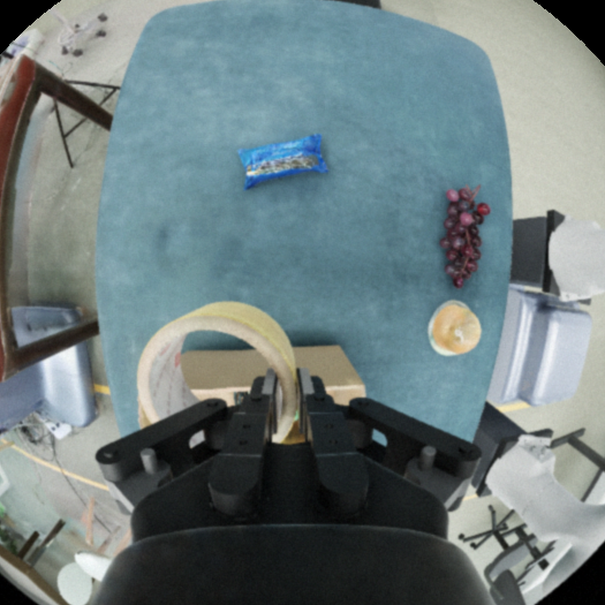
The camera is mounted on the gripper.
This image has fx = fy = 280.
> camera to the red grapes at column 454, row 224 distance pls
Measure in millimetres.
367
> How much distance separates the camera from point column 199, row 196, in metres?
0.365
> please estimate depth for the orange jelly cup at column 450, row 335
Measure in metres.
0.368
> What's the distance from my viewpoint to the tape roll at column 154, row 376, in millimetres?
140
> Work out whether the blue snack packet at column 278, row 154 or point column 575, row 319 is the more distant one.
point column 575, row 319
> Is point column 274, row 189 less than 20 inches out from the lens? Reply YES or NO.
YES
